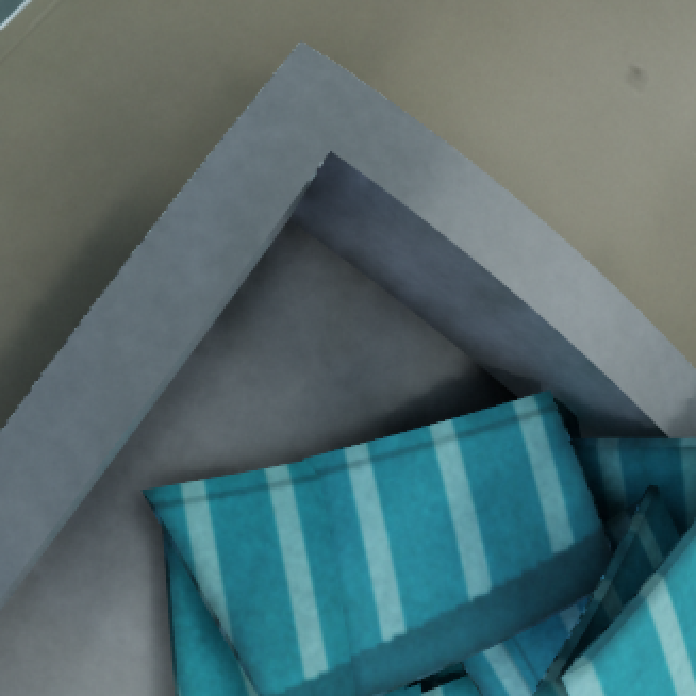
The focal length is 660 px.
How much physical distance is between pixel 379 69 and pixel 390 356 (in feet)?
0.342

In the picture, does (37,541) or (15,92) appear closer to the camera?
(37,541)

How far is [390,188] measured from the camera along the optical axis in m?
0.154

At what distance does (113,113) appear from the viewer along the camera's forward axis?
7.79 inches

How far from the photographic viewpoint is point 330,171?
0.161 m

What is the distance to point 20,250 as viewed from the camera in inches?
7.29

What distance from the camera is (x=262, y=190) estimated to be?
0.146 metres

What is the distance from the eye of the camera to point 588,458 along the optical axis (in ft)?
0.612

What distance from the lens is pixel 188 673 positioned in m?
0.172

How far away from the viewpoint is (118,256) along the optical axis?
0.635ft

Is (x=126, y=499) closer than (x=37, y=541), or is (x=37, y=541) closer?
(x=37, y=541)

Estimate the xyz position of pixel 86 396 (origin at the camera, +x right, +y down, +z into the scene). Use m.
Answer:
(-0.055, 0.011, 0.130)

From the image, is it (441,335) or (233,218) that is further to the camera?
(441,335)

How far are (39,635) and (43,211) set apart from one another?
0.135 m

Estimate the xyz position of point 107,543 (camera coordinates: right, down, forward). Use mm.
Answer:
(-70, 59, 180)

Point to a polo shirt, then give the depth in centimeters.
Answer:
(328, 614), 17.7 centimeters

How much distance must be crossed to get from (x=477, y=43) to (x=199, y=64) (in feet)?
0.362

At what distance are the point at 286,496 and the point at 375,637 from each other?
49mm
